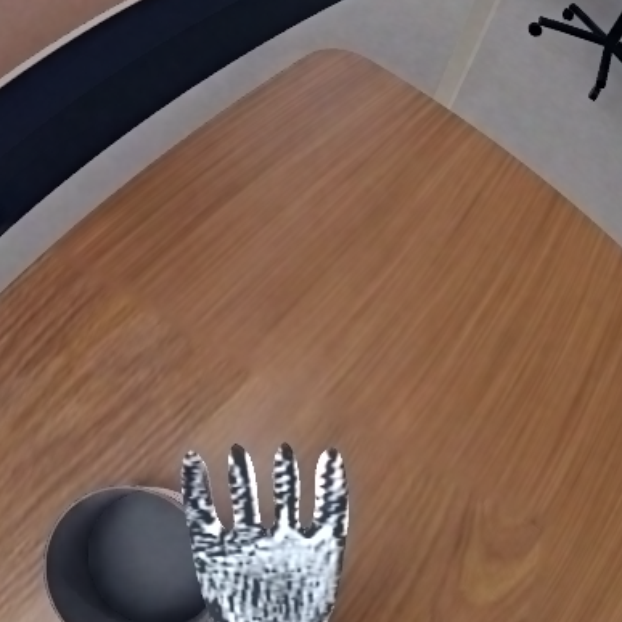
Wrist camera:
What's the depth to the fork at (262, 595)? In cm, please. 7.3 centimetres
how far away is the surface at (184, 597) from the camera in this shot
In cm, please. 17.8 centimetres
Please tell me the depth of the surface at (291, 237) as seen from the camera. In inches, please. 10.0 inches
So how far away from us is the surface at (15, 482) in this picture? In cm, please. 18.6 centimetres
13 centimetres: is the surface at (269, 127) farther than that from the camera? Yes
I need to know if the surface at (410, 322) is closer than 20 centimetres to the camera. No
